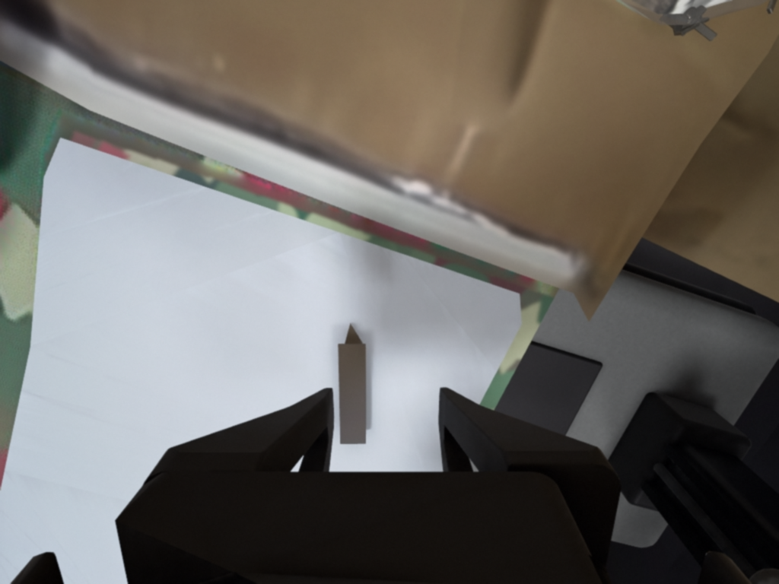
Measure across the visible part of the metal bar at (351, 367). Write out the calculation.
True size ≈ 5.7 cm
Endpoints: (351, 325), (351, 443)
Apparent size = 443 - 325 = 118 px
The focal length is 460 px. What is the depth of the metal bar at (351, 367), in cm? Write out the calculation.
Distance = focal length * true size / apparent size = 460 * 5.7 / 118 = 22.2 cm
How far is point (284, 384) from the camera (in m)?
0.22
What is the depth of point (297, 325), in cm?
20.8
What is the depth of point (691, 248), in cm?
28.2
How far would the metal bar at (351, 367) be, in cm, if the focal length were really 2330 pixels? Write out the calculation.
Distance = focal length * true size / apparent size = 2330 * 5.7 / 118 = 112.6 cm
